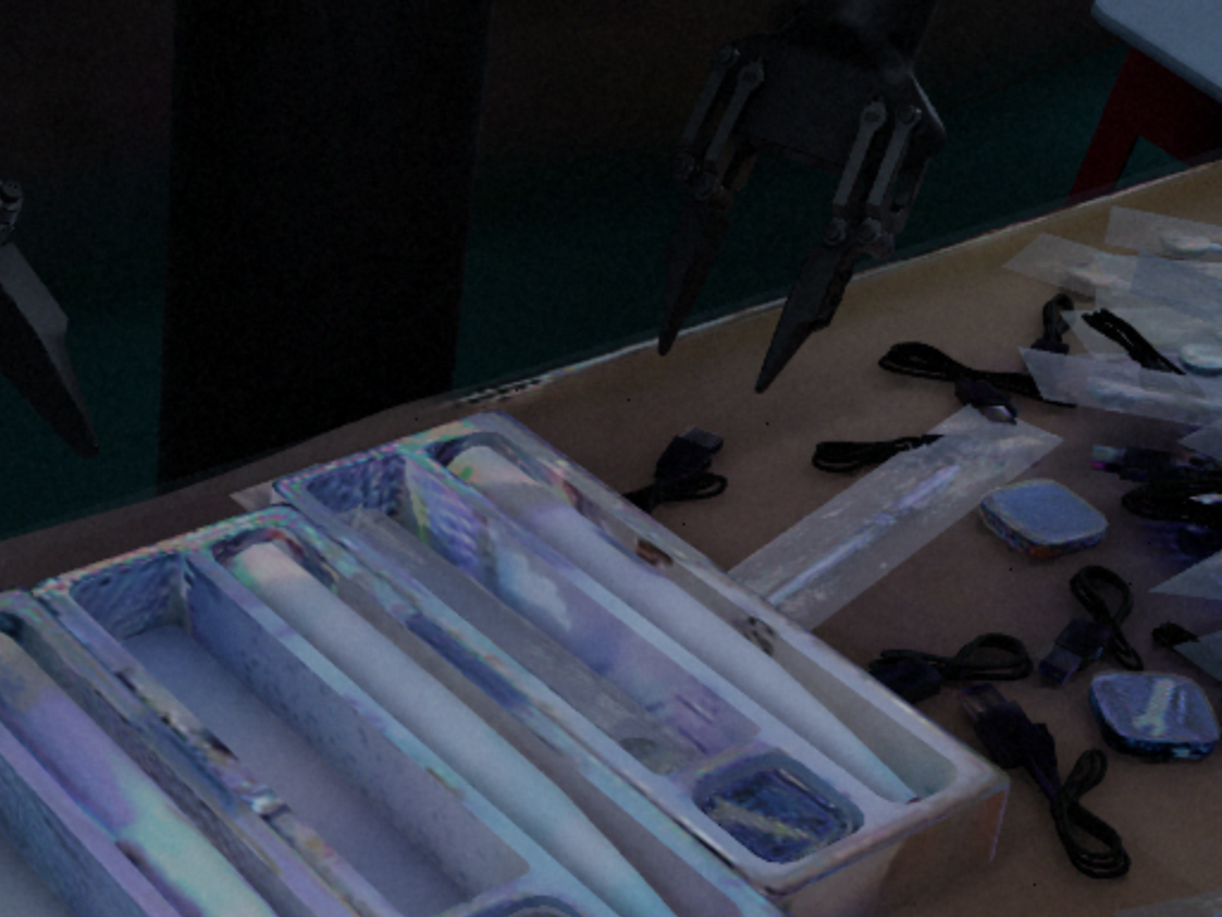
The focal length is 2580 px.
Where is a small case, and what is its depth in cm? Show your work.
Pixel: (1158, 727)
Edges: (1091, 711), (1216, 718)
Span in the image = sqrt((1216 - 1091)**2 + (718 - 711)**2) = 125 px
Physical span ~ 4.2 cm
Distance = focal length * physical span / span in the image = 2580 * 4.2 / 125 = 86.7 cm
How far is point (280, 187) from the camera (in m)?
1.026
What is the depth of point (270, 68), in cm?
100.0
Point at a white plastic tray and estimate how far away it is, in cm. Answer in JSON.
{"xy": [375, 808], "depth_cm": 82.5}
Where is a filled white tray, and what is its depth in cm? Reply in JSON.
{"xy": [547, 567], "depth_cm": 89.7}
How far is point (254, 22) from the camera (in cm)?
99.4
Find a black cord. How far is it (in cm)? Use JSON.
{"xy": [676, 462], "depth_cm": 100.3}
